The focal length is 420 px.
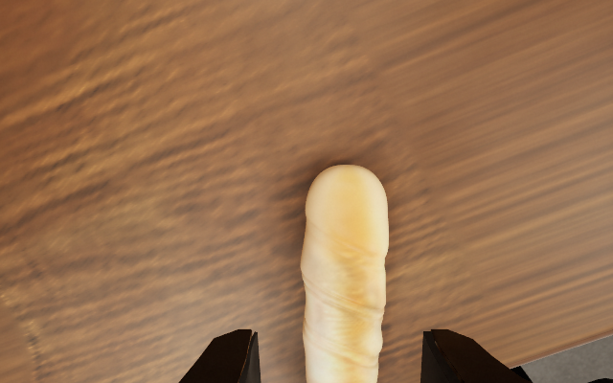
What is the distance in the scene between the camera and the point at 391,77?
0.16 m

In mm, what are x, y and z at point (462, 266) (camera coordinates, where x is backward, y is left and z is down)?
(-176, -65, 31)

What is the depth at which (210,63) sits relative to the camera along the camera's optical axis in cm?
15.6

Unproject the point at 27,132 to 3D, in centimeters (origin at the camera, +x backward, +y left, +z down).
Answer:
(-16.2, 10.7, -2.3)

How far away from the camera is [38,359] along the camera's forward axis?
188 mm

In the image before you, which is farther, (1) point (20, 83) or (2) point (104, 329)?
(2) point (104, 329)

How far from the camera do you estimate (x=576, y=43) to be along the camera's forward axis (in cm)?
15.3

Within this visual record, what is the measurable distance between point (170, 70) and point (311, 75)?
5.2 centimetres

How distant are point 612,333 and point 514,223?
7.2 centimetres

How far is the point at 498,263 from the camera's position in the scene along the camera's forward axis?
17.5 cm

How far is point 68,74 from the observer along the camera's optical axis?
0.16 meters

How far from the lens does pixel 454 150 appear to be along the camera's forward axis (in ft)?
0.54

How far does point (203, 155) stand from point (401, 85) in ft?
0.26

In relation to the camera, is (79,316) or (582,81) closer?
(582,81)

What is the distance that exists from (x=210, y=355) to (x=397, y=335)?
99mm

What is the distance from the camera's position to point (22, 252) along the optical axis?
0.574 ft
